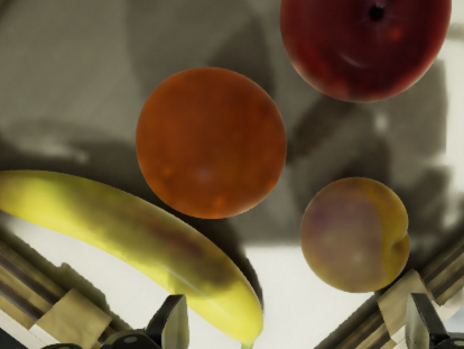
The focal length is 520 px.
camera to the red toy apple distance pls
20.2 centimetres or so.
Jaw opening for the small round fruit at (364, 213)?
5.7 centimetres, roughly.
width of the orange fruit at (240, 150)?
That'd be about 6.9 centimetres.
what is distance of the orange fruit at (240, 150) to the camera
It's roughly 22.5 centimetres from the lens.
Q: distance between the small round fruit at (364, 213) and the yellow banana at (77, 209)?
It comes to 14.4 centimetres.
